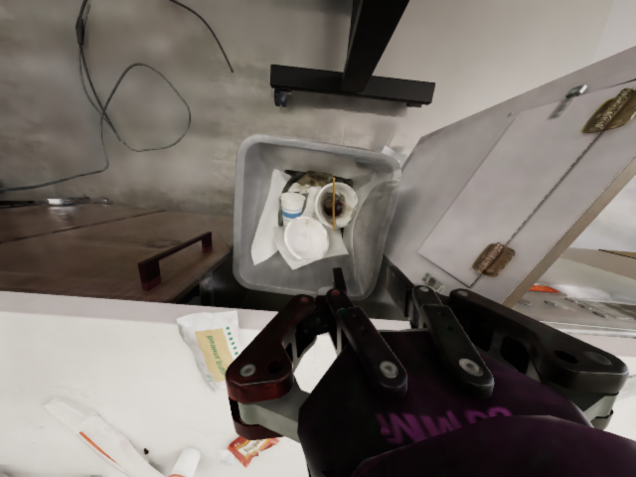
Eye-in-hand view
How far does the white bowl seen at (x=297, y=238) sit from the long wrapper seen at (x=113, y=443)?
Roughly 0.568 m.
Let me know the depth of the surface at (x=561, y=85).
0.367 m from the camera.
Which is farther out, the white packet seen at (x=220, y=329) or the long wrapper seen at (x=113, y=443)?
The long wrapper is further.
